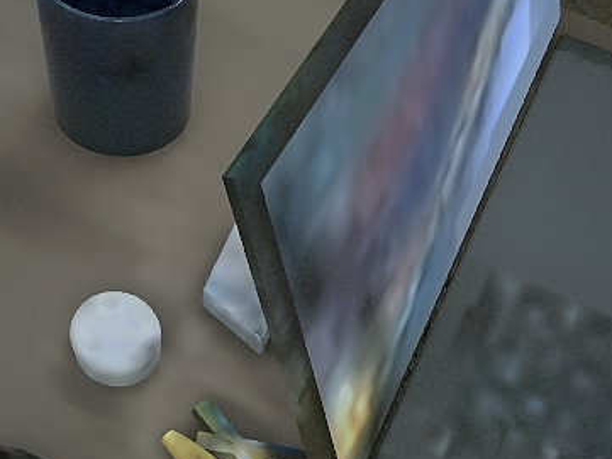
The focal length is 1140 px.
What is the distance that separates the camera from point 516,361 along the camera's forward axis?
22.27 inches

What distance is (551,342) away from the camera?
574 mm

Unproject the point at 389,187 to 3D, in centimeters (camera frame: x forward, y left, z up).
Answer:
(48.5, -3.5, 1.8)

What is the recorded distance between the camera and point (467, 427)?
54.3cm

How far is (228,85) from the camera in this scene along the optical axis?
0.668m

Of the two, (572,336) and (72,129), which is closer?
(572,336)

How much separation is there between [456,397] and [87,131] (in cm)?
24.2

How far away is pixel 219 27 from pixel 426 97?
22.8 centimetres

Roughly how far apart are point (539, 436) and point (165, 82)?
258mm

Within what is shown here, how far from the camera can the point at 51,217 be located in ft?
1.984

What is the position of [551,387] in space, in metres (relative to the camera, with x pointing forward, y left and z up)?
(0.560, -0.120, -0.077)

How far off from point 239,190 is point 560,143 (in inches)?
12.17

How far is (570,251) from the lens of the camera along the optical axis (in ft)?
1.987

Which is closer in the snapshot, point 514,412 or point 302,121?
point 302,121

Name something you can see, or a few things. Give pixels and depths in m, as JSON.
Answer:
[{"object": "dark blue mug", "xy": [148, 41], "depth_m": 0.560}, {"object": "white cap", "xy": [114, 337], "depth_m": 0.544}]

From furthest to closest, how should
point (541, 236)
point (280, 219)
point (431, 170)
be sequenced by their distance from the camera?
point (541, 236) > point (431, 170) > point (280, 219)

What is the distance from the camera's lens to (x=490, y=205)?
616 mm

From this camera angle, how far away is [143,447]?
21.27 inches
